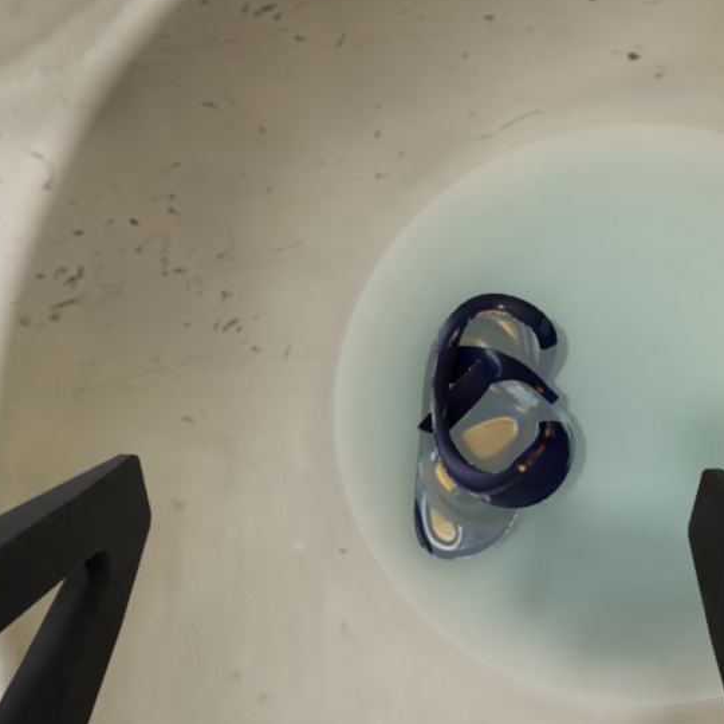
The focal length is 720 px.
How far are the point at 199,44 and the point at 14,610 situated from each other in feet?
0.602

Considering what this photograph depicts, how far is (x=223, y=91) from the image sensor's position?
9.57 inches

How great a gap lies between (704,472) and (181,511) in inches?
9.96

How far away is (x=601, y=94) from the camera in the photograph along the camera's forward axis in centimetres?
31.0

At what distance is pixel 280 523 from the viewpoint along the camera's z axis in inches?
14.29

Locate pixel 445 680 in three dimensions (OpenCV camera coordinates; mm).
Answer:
(45, 162, 375)

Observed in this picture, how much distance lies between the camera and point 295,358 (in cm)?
35.9

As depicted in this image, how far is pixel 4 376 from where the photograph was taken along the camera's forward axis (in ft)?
0.783

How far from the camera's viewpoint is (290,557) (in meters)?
0.364

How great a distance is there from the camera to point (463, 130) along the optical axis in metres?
0.323

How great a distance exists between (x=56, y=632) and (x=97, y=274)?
0.171m

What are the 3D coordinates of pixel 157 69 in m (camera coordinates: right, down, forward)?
(-0.060, -0.088, 0.218)

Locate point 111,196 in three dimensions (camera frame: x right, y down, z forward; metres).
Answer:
(-0.080, -0.055, 0.241)

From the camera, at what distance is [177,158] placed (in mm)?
252

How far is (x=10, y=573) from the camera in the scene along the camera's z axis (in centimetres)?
8.5

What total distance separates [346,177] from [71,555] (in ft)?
0.816
